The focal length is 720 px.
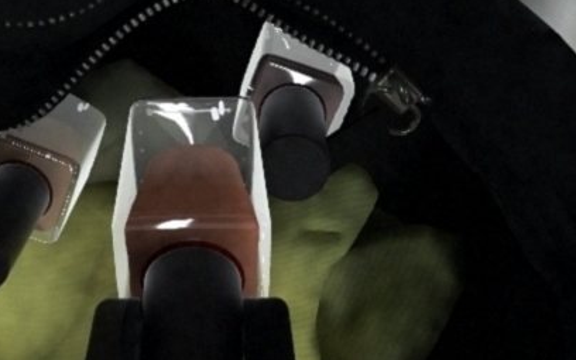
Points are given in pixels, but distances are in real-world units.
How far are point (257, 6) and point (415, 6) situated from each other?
0.125 feet

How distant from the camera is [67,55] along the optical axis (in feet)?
0.576

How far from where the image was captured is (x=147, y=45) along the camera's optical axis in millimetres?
232

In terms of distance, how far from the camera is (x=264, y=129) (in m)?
0.171

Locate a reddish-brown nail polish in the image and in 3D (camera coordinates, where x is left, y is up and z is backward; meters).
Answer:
(211, 201), at (0.013, -0.004, -0.121)

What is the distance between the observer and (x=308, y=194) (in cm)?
16.6

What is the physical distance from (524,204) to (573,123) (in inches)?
1.02

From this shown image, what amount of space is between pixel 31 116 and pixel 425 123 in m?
0.140

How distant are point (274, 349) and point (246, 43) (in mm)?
151

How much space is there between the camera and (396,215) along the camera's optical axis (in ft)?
0.901

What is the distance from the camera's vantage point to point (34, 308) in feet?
0.759

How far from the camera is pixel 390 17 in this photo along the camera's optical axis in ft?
0.530

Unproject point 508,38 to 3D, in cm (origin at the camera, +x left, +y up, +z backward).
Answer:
(-4.5, 2.9, -15.5)

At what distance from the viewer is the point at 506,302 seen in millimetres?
258

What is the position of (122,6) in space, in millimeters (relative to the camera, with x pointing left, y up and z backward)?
(40, 42, -170)
